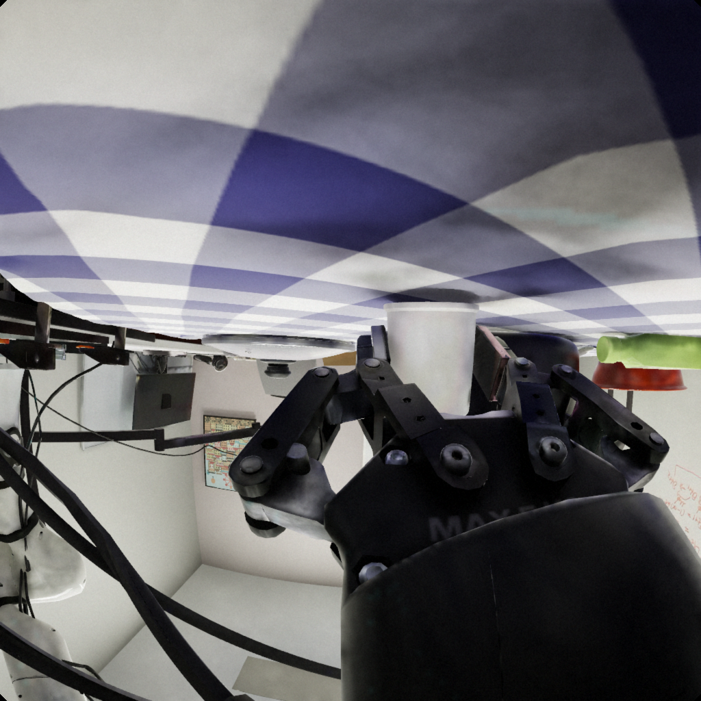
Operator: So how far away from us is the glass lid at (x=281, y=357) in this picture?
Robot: The image puts the glass lid at (x=281, y=357) at a depth of 479 mm.
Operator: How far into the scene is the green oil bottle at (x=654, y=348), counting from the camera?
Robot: Relative to the camera, the green oil bottle at (x=654, y=348) sits at a depth of 202 mm.
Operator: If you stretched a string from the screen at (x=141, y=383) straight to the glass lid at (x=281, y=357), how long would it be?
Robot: The screen at (x=141, y=383) and the glass lid at (x=281, y=357) are 1661 mm apart.
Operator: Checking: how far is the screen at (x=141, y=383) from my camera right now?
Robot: By my estimate, the screen at (x=141, y=383) is 1698 mm from the camera.
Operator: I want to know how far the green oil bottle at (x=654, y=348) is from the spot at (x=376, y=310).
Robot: The distance from the green oil bottle at (x=654, y=348) to the spot at (x=376, y=310) is 240 mm.
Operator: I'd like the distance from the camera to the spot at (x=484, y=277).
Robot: The z-distance from the camera to the spot at (x=484, y=277) is 114 mm.
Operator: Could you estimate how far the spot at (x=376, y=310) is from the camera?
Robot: The spot at (x=376, y=310) lies at roughly 203 mm from the camera.
